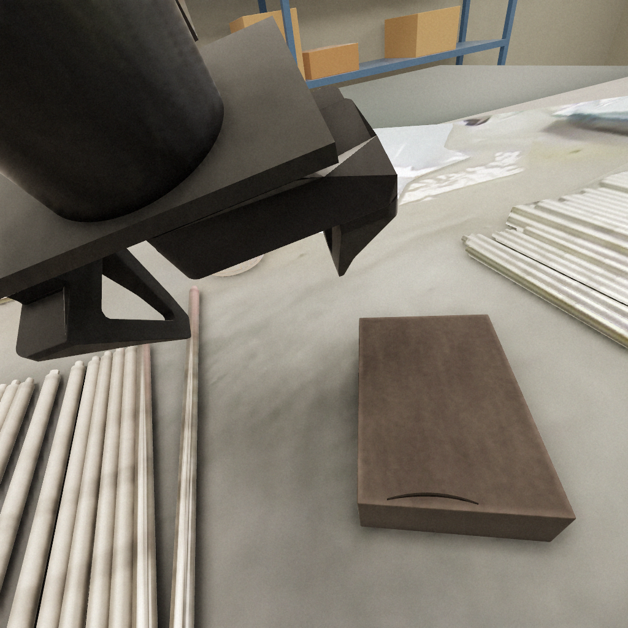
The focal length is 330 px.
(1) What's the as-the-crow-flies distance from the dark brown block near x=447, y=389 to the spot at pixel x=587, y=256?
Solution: 17.6 centimeters
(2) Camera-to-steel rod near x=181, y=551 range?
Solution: 12.6 centimeters
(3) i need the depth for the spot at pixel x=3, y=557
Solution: 13.5 centimeters
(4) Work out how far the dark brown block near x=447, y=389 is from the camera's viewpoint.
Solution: 14.4 centimeters
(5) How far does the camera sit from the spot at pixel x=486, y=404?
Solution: 13.6 centimeters
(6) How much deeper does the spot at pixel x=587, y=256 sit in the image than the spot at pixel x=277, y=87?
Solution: 14.3 centimeters
